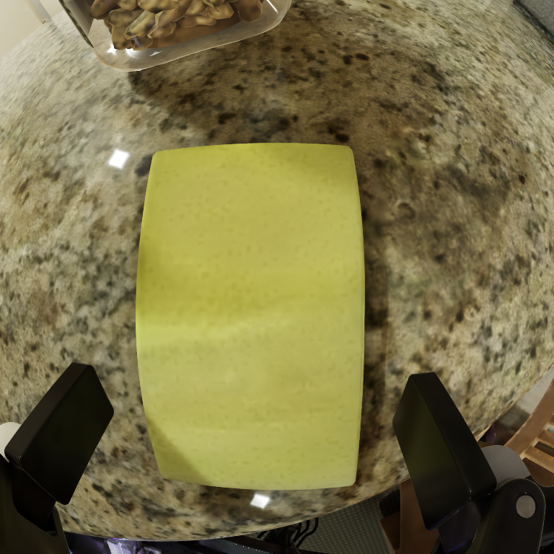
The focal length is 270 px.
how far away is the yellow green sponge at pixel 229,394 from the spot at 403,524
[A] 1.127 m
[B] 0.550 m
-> A
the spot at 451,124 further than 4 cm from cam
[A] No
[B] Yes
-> B
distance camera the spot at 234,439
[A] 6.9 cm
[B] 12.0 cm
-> A
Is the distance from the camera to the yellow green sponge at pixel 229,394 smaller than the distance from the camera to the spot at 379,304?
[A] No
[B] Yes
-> B
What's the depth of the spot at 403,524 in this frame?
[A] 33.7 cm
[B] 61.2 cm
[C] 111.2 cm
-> B
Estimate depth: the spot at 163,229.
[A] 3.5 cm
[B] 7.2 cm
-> B
